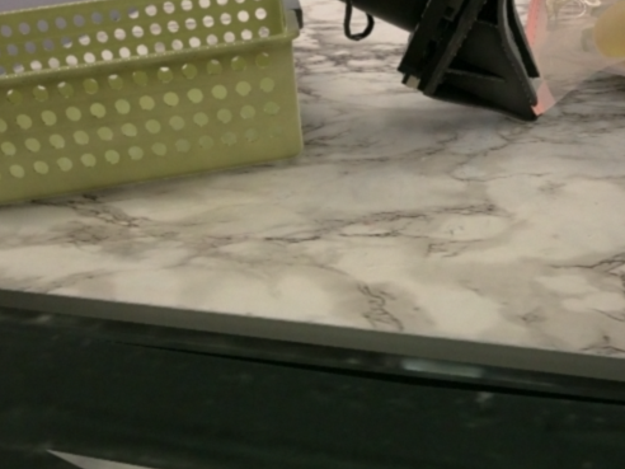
What's the front-to-back distance from the surface at x=516, y=341 to the green plastic basket near x=71, y=129, relative to the camera? Use inches. A rough figure will do. Answer: 6 inches
What's the 3D distance the surface at x=513, y=22 to the green plastic basket near x=71, y=129? Use inches. A rough figure will do. Answer: 11 inches
Is the surface at x=203, y=162 nearer to the camera than the surface at x=398, y=319, or the other way round? Answer: The surface at x=398, y=319
